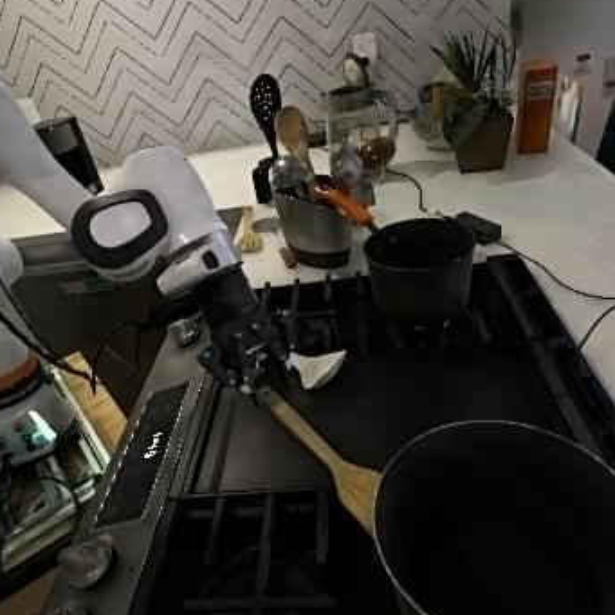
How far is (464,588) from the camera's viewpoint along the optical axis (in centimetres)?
43.7

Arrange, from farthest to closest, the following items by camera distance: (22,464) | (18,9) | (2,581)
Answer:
(18,9)
(22,464)
(2,581)

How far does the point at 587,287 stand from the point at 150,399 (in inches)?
29.87

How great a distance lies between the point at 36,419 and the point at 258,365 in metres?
0.441

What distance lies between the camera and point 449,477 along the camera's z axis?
1.522 ft

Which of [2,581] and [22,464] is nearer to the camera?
[2,581]

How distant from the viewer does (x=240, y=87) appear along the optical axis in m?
1.872

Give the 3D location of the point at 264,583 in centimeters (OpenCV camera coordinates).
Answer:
(-4.3, 27.4, 47.3)

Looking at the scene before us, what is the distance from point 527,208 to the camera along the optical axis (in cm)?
114.3

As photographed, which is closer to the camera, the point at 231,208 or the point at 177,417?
the point at 177,417

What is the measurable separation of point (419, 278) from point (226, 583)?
0.465 meters

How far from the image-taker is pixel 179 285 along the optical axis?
575 millimetres

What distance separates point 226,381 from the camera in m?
0.626

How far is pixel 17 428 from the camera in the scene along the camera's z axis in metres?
0.893

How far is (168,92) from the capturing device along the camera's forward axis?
1893mm

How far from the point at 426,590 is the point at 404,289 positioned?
0.411 metres

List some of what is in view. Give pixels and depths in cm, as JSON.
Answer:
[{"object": "grey saucepan", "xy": [413, 255], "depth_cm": 87.2}, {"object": "wooden spatula", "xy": [361, 500], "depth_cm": 52.7}, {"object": "black slotted utensil", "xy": [271, 139], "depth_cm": 108.7}, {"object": "large grey pot", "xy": [457, 534], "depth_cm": 48.1}]

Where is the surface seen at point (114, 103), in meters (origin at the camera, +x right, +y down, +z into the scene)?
(-0.739, -0.765, 1.922)
